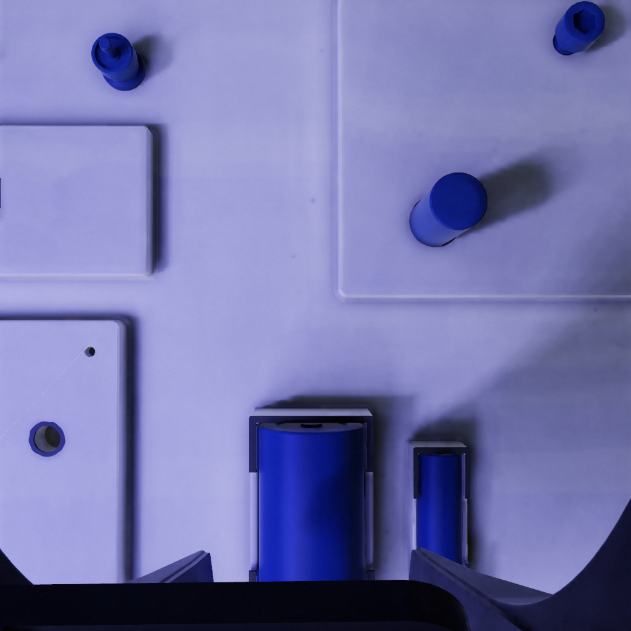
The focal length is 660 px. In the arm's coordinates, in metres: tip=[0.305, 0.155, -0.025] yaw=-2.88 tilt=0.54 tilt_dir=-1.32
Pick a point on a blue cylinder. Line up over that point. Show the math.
Blue cylinder: at (430, 215)
Where the gripper would land: (311, 524)
Offset right in the image ≈ 0.034 m
Offset up in the image ≈ 0.087 m
Image right, in the arm's axes = (cos(yaw), sin(yaw)) = (cos(-2.88), sin(-2.88)) = (-0.966, -0.259)
Image up, in the arm's axes = (-sin(yaw), cos(yaw)) = (0.259, -0.966)
Move = offset right · image right + offset up · image up = 0.034 · (-0.966, -0.259) + 0.087 · (0.259, -0.966) = (-0.010, -0.093) m
Target = tip + move = (0.305, 0.155) + (-0.010, -0.093) = (0.295, 0.062) m
Length of the move = √((-0.010)² + (-0.093)²) = 0.094 m
Lined up to begin with (within 0.02 m)? 0.094 ≥ 0.02, so no
